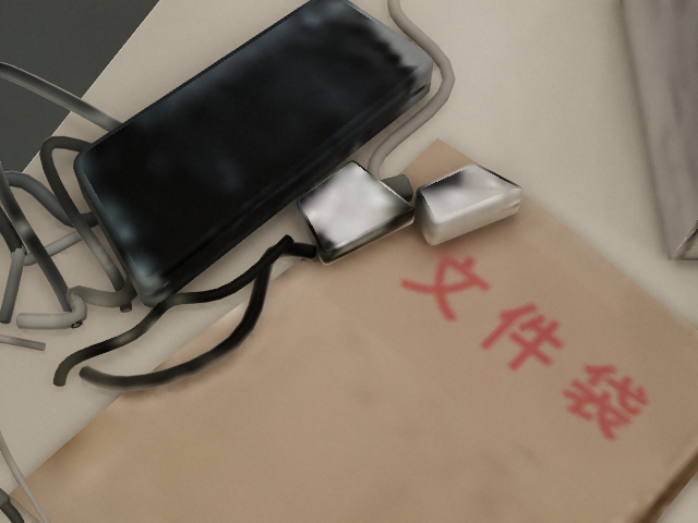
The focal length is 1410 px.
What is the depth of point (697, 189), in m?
0.82
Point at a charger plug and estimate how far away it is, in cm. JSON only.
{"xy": [329, 219], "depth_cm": 86.0}
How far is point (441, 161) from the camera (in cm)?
90.0
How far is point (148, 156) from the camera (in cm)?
85.7
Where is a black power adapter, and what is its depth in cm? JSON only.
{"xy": [331, 70], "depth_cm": 88.4}
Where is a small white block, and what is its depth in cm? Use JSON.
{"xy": [469, 201], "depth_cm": 84.9}
